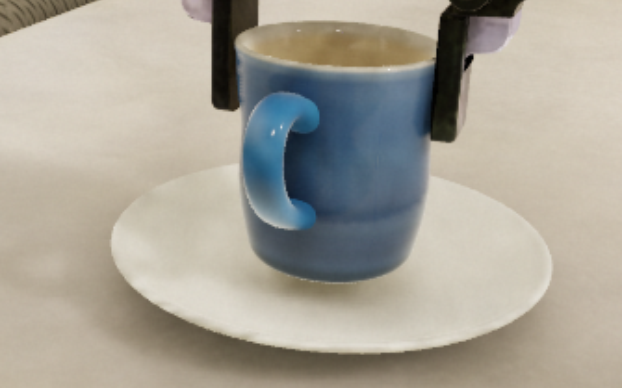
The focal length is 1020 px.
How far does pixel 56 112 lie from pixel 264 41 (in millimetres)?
202

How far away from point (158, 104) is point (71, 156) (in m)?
0.083

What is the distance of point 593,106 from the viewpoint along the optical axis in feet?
1.759

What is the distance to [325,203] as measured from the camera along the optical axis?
0.290 meters

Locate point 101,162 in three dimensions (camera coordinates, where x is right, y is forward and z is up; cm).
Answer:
(-8.9, 42.8, 1.3)

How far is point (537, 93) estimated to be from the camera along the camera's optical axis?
55.4 cm

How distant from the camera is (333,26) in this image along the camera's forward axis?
12.97 inches

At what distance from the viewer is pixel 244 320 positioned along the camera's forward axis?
288 mm

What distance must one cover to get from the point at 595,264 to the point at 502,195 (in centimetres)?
6.4

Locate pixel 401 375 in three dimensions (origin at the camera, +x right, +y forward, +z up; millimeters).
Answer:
(25, 287, -51)

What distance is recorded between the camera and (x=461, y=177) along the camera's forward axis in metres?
0.433

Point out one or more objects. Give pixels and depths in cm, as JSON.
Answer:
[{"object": "blue cup", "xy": [325, 136], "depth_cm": 28.2}]

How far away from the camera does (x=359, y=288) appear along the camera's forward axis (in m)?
0.321

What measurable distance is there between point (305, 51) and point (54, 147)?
0.161m

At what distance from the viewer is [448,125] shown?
29.0 cm

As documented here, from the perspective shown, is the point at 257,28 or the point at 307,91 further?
the point at 257,28
